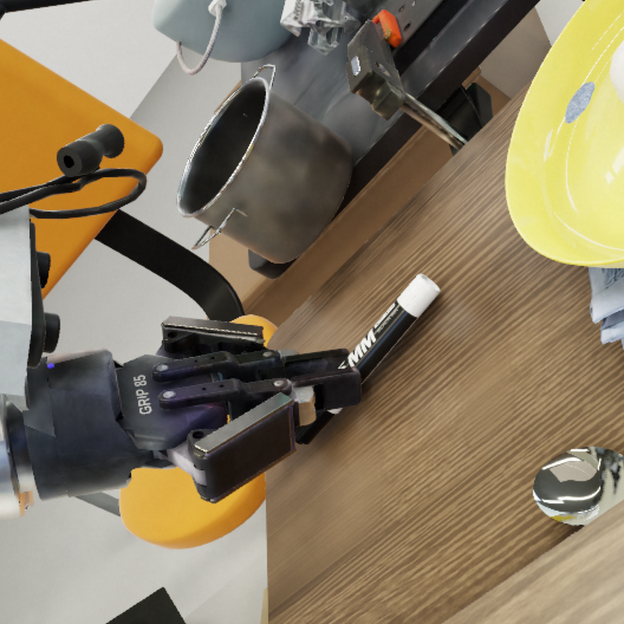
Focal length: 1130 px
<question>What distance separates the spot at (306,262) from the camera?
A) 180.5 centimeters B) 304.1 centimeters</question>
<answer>A</answer>
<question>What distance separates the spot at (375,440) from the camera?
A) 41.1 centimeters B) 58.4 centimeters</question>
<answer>B</answer>
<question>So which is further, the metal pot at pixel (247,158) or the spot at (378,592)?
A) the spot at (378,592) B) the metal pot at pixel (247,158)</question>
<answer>B</answer>
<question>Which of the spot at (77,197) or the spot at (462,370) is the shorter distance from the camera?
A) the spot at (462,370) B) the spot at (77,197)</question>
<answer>A</answer>
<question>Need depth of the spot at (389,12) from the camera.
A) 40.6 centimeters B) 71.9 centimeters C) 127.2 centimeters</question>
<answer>B</answer>
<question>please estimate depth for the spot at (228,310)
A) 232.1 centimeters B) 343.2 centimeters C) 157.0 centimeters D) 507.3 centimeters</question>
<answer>C</answer>
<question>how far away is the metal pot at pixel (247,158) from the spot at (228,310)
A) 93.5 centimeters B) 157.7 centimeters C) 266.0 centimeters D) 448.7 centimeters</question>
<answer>A</answer>
